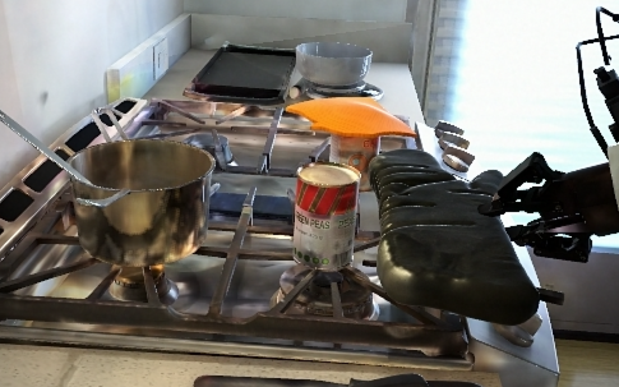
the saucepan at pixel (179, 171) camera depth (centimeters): 94.1
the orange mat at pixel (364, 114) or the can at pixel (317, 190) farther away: orange mat
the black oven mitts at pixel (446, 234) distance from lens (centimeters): 77.4
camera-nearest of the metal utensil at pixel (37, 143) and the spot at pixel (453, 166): metal utensil at pixel (37, 143)
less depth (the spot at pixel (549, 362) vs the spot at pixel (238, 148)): spot at pixel (549, 362)
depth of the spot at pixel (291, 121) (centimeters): 151.5
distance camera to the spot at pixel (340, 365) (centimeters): 76.2
